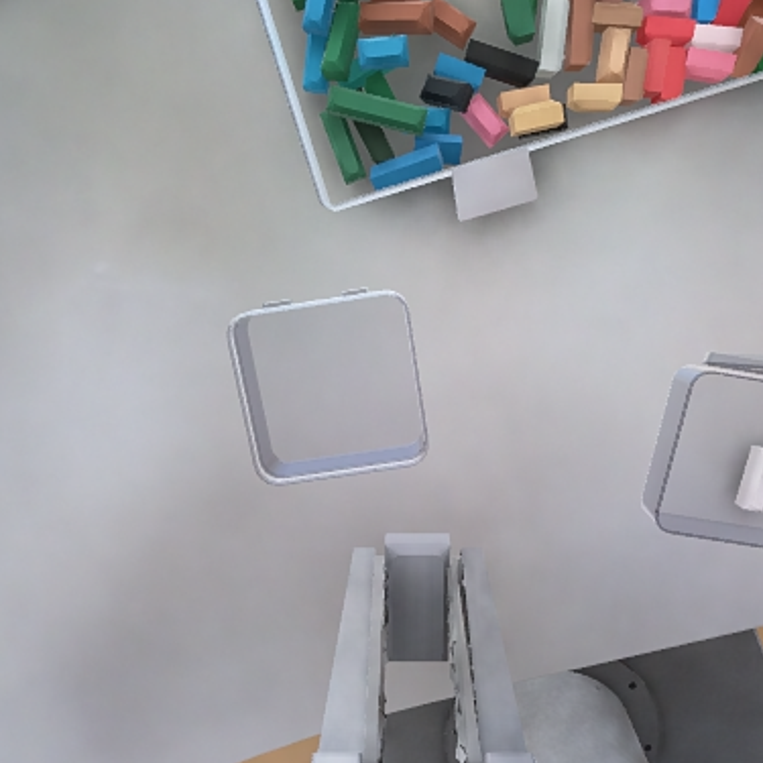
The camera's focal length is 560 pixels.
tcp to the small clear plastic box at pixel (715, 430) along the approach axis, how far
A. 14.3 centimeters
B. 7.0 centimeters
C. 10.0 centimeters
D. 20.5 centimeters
B
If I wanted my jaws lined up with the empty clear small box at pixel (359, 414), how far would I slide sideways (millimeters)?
17 millimeters left
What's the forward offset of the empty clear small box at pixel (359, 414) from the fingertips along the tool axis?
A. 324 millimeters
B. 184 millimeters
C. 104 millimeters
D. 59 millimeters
D
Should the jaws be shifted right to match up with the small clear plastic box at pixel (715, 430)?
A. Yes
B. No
A
